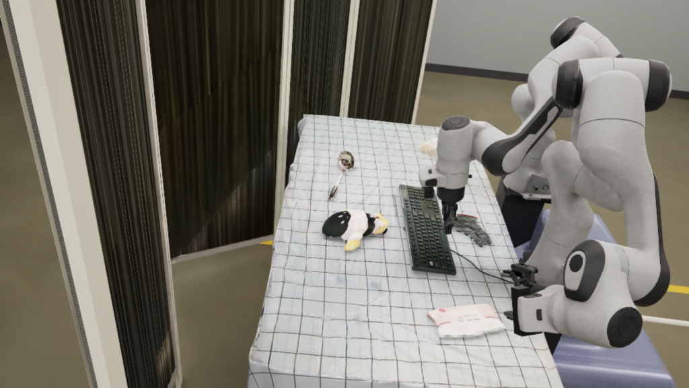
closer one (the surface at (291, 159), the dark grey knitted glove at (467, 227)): The dark grey knitted glove at (467, 227).
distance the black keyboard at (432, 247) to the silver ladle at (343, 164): 0.54 meters.
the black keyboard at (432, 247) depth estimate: 1.58 meters.
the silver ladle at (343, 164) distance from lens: 1.97 meters.
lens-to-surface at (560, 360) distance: 1.73 meters.
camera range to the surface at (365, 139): 2.18 meters.
